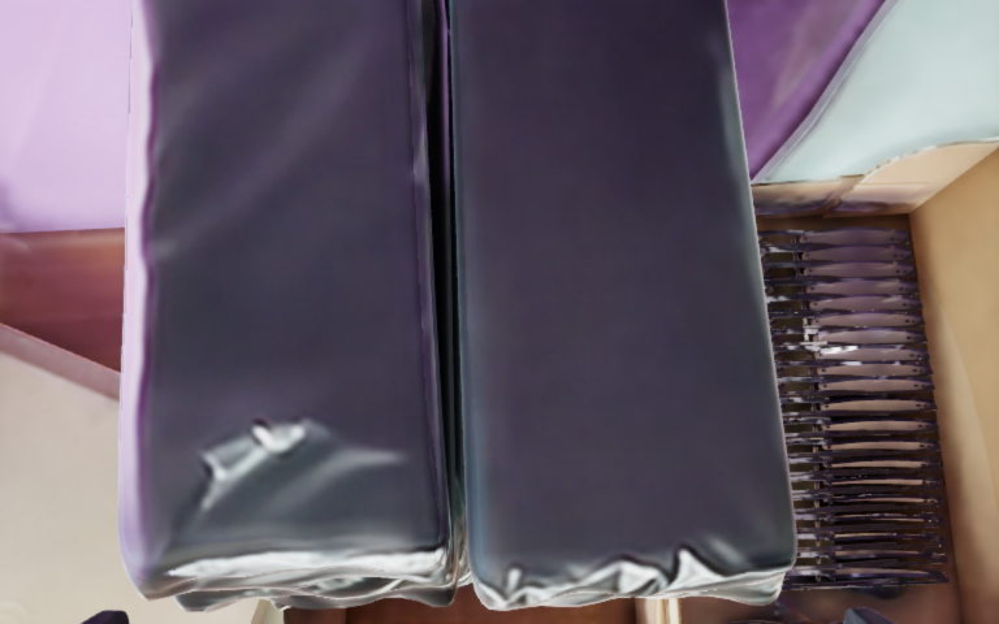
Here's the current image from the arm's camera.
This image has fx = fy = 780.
Query: From the fingertips, how far forward (along the gripper axis) is the spot at pixel (167, 204)? In cm, please. Digits only.
Result: 9.9
Query: Sideways distance, fingertips to the spot at pixel (982, 219)? In cm, please. Digits only. Use signs: + is left.
Result: -24.8
Query: How far is the spot at pixel (747, 186) beyond where the jaws currently end, along the gripper axis? In cm, please. Digits only.
Result: 10.8
Query: How far must I push the gripper forward so the fingertips line up with the spot at pixel (982, 219)? In cm, please. Digits only.
Result: 30.1
Query: Is the spot at pixel (747, 186) within 4 cm of the gripper's line of approach? Answer yes or no.
Result: No.
